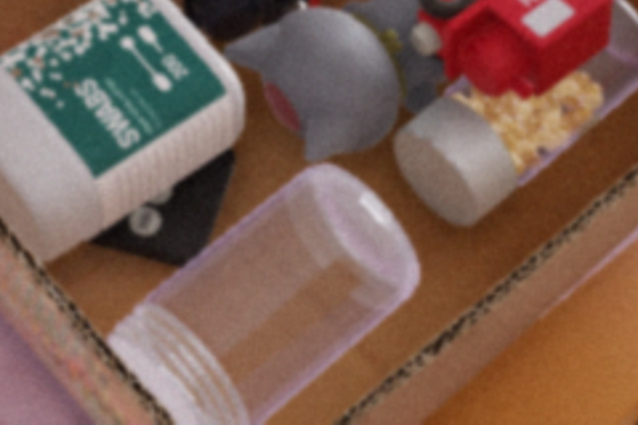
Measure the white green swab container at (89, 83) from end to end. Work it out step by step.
Real size ≈ 6.6 cm
Edges: (76, 10), (185, 176)
Size in the image = √((185 − 76)² + (176 − 10)²) = 199 px
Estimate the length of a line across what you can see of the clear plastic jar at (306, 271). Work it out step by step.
Real size ≈ 8.9 cm
Edges: (172, 386), (384, 206)
Size in the image = √((384 − 172)² + (386 − 206)²) = 278 px
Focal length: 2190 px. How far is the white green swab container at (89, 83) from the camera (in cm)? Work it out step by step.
Distance = focal length × real size / size in the image = 2190 × 6.6 / 199 = 72.6 cm
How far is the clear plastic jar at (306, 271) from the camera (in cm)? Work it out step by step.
Distance = focal length × real size / size in the image = 2190 × 8.9 / 278 = 70.1 cm
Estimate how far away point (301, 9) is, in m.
0.752
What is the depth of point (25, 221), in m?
0.701
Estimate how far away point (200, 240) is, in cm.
73.0
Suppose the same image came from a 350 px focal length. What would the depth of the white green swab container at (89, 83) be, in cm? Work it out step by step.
Distance = focal length × real size / size in the image = 350 × 6.6 / 199 = 11.6 cm
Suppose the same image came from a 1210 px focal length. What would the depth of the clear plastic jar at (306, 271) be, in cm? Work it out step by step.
Distance = focal length × real size / size in the image = 1210 × 8.9 / 278 = 38.7 cm
